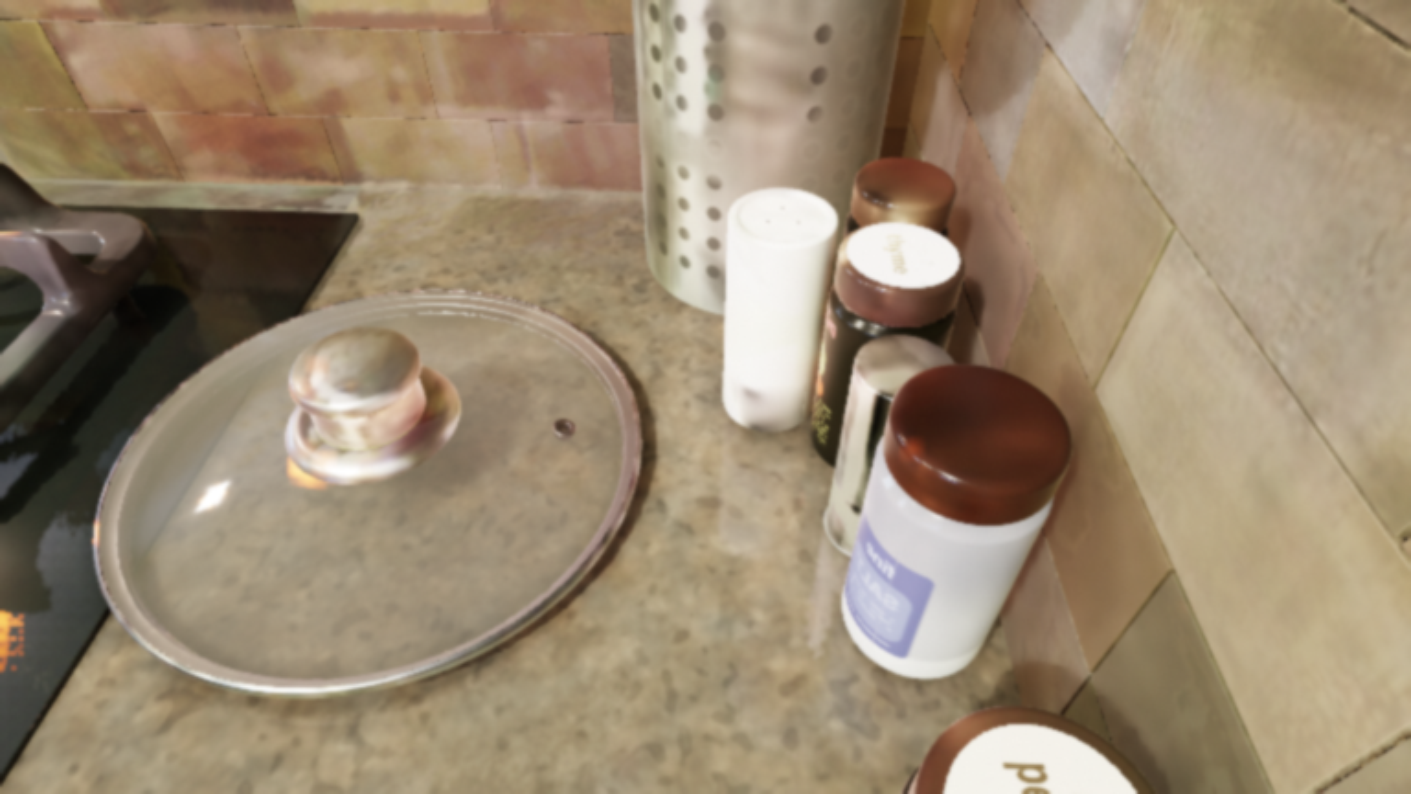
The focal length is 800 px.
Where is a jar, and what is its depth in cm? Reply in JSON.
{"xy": [901, 609], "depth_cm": 22.5}
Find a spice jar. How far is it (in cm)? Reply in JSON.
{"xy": [774, 370], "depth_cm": 29.8}
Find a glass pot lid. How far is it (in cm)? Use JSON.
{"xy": [353, 442], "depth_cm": 27.2}
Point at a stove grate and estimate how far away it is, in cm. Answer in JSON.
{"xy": [120, 261], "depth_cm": 35.1}
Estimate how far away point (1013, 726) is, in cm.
14.9
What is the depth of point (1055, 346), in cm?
22.7
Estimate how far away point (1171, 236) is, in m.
0.171
